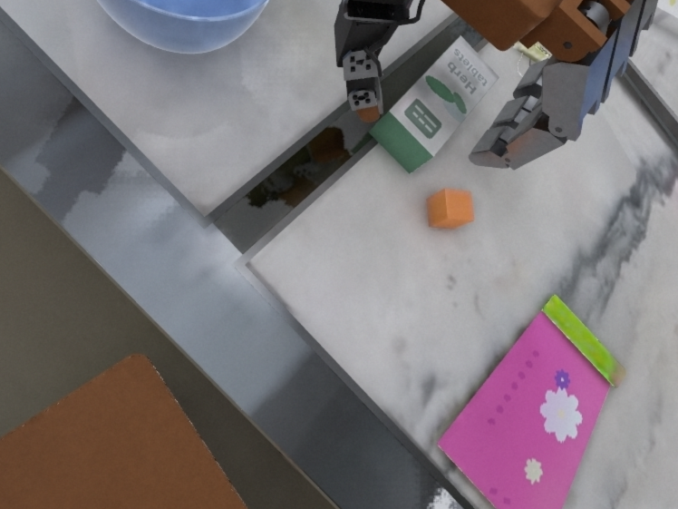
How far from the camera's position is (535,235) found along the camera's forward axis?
47.1 centimetres

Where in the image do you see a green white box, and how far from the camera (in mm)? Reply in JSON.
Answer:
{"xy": [450, 105], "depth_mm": 410}

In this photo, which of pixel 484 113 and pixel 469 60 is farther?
pixel 484 113

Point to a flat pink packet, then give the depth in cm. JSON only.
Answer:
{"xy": [543, 400], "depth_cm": 42.1}

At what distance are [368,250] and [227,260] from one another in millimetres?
125

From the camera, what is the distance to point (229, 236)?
1.109 feet

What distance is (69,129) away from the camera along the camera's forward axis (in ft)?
1.00

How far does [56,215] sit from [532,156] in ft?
1.18

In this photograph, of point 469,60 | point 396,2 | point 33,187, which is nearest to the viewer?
point 396,2

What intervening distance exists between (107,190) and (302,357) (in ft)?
0.64

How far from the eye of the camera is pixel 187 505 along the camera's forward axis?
0.33m

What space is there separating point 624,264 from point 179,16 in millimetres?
512

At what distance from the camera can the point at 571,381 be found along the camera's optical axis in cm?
43.9

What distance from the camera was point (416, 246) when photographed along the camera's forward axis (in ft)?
1.34

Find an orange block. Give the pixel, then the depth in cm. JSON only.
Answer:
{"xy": [442, 212], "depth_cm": 40.0}

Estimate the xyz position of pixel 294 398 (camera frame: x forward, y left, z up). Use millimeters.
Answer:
(330, 36, -112)

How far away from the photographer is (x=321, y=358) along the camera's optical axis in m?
0.35

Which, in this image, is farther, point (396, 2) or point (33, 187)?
point (33, 187)

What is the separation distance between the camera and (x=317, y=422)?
0.33 m

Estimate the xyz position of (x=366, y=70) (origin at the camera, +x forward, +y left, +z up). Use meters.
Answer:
(0.298, -0.017, 0.124)
